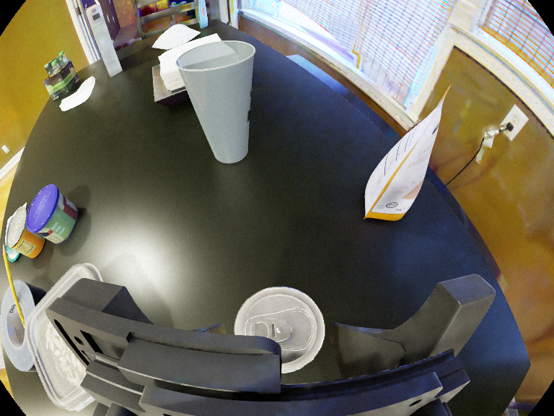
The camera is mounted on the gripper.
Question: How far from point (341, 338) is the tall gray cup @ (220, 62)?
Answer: approx 33.7 centimetres

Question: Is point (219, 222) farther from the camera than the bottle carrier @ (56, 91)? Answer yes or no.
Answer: No

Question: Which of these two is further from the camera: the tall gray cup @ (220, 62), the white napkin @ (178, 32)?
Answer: The white napkin is further away.

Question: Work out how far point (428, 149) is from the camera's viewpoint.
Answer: 20.1 centimetres or so.

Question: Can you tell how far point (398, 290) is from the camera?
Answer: Looks like 25.6 centimetres.

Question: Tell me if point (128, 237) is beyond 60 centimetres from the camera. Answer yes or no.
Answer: No

